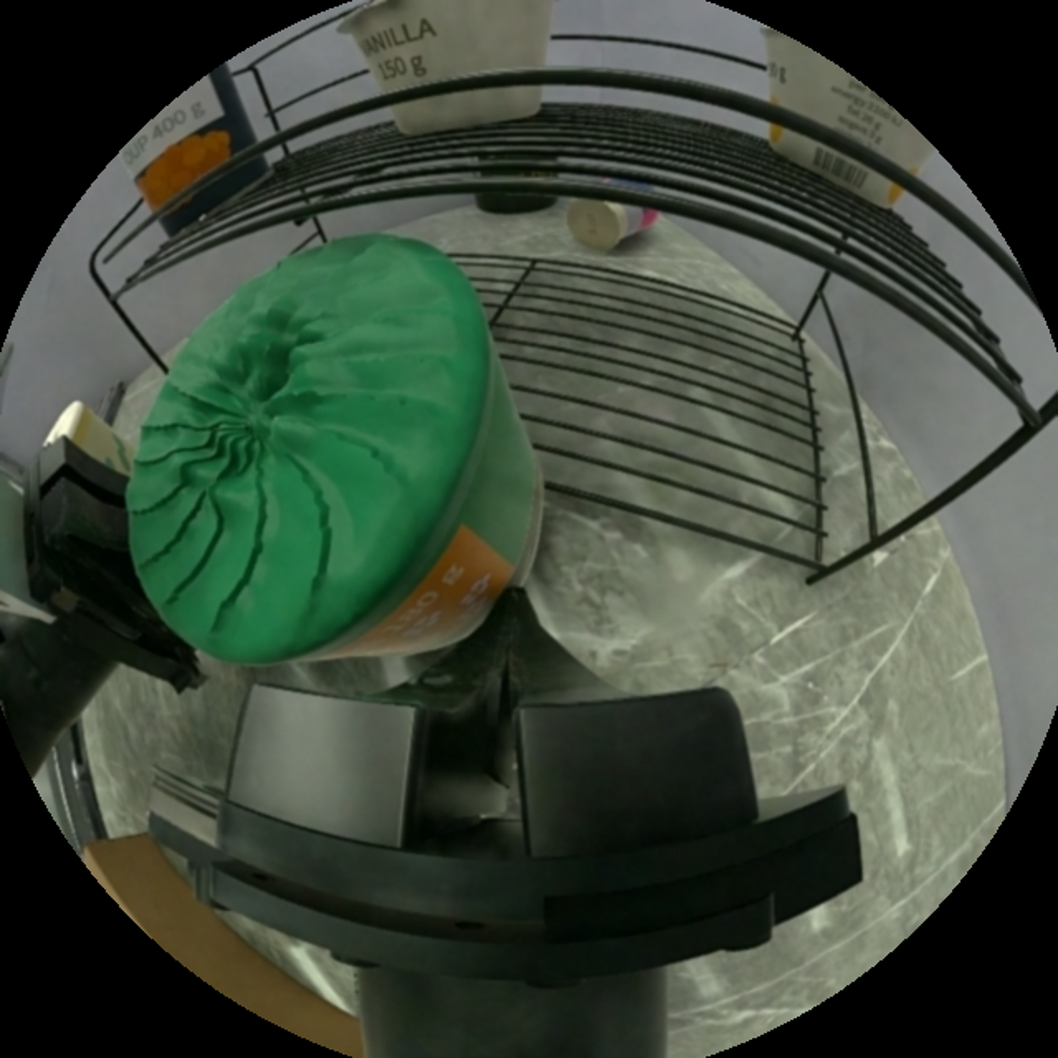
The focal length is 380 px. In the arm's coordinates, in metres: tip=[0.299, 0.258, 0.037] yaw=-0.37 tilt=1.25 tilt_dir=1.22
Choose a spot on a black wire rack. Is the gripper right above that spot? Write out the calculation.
Black wire rack: at (546, 121)
Spot straight below the gripper: (519, 589)
Gap right in the picture ≈ 0.021 m
Gap up in the picture ≈ 0.152 m
Picture right, in the arm's axes = (cos(yaw), sin(yaw)) = (cos(-0.37), sin(-0.37)) = (0.932, -0.362)
Picture up, in the arm's axes = (-sin(yaw), cos(yaw)) = (0.362, 0.932)
Move = gap right · picture right + gap up · picture up = 0.021 · (0.932, -0.362) + 0.152 · (0.362, 0.932) = (0.075, 0.134) m
Goal = tip + move = (0.299, 0.258) + (0.075, 0.134) = (0.374, 0.392) m
Length of the move = √(0.075² + 0.134²) = 0.154 m
Lined up (within 0.02 m)? 0.154 ≥ 0.02, so no
